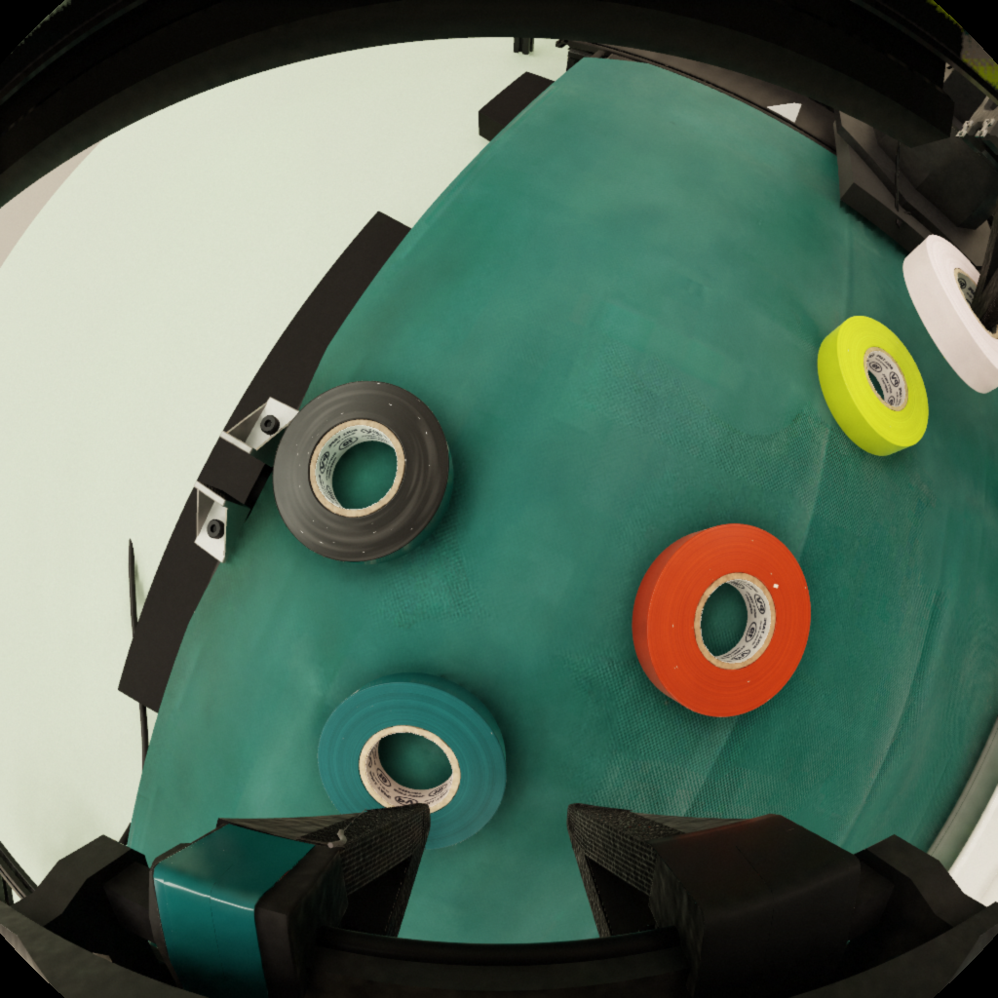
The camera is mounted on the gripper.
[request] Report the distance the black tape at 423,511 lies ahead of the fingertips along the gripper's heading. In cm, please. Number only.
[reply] 2.9
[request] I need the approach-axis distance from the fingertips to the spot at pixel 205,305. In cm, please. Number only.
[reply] 14.4
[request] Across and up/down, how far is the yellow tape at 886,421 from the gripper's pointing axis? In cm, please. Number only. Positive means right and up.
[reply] 19.5, 14.3
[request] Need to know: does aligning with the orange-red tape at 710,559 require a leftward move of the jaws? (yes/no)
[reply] no
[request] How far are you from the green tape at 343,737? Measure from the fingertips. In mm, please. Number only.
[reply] 64
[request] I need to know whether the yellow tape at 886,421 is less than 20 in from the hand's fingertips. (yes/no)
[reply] yes
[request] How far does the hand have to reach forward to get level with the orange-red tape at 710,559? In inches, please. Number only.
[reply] 1.2
